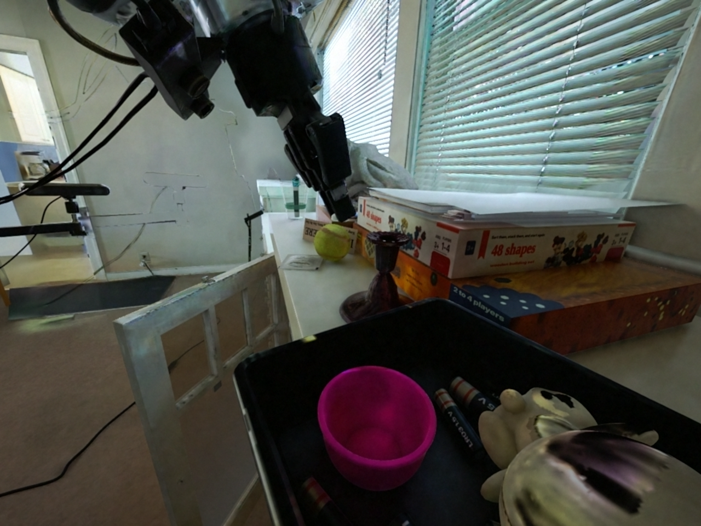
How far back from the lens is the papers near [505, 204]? 312 mm
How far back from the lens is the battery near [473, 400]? 170 mm
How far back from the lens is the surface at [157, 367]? 516 mm
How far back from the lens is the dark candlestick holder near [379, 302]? 282 mm
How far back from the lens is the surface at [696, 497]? 68 mm
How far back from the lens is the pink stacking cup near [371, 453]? 146 mm
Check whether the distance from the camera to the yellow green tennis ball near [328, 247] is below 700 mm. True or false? true
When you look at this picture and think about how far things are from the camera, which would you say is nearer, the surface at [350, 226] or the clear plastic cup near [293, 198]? the surface at [350, 226]
